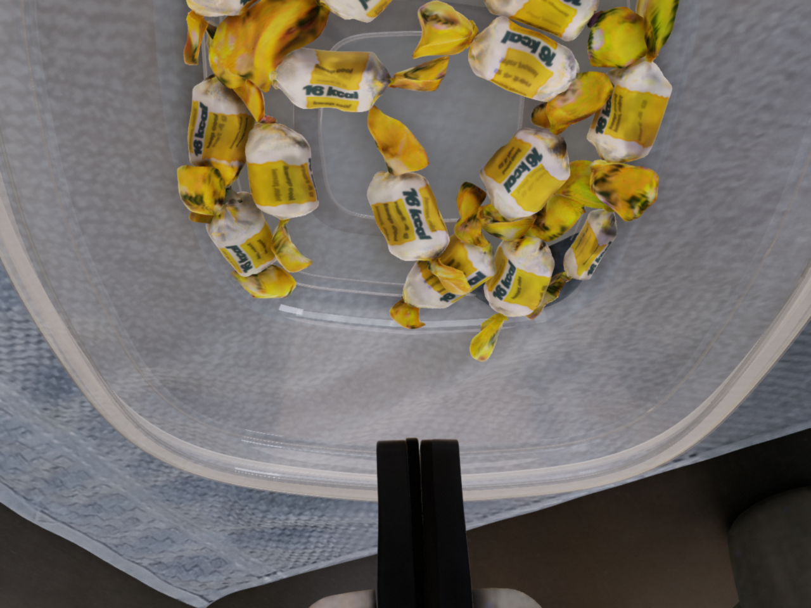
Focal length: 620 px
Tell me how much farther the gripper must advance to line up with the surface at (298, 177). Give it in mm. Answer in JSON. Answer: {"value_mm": 78}
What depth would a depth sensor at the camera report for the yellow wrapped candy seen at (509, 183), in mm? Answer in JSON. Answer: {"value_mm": 166}
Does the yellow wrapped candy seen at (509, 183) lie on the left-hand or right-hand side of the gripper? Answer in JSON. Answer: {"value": "right"}
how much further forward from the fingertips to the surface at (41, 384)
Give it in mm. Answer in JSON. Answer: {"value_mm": 91}
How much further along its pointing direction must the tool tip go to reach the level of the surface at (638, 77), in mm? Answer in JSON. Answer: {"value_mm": 79}
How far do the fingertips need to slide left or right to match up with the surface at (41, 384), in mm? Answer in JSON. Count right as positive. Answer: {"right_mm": -137}
